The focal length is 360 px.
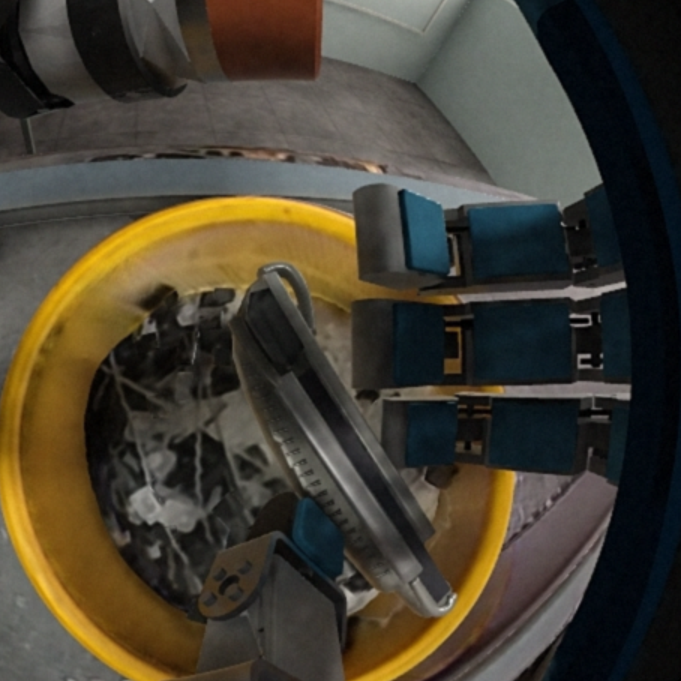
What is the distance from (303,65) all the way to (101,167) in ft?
0.61

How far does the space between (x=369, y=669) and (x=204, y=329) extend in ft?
0.60

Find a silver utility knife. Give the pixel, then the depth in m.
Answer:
(273, 329), 0.125 m

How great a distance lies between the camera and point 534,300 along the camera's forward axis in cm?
10.2

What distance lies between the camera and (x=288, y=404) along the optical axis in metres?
0.12

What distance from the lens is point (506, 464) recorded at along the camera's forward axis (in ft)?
0.38

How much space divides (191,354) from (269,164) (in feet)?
0.60

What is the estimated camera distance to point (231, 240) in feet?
0.58

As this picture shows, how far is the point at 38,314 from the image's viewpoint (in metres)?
0.10

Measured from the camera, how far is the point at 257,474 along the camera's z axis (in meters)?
0.15

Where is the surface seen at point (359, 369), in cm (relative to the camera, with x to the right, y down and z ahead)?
(0.5, 0.8, 9.8)

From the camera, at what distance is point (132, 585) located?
115mm

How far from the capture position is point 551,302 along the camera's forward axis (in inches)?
3.94

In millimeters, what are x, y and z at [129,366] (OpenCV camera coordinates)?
(-103, 14, 157)

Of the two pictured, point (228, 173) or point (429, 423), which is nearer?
point (429, 423)

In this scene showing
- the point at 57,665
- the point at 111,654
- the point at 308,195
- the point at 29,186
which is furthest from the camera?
the point at 308,195

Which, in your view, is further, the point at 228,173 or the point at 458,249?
the point at 228,173

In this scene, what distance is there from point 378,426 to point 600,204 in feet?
0.48
